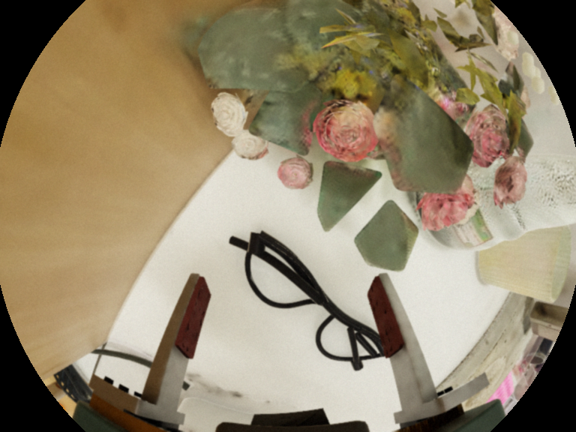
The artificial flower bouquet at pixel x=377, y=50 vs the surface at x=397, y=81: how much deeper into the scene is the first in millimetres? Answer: 24
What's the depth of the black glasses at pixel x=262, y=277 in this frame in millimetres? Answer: 126
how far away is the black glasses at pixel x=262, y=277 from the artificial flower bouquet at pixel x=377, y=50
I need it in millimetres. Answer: 136
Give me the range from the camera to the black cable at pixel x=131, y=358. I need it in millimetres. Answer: 119
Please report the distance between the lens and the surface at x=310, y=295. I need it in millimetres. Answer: 114
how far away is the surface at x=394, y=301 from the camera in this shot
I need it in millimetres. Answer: 79
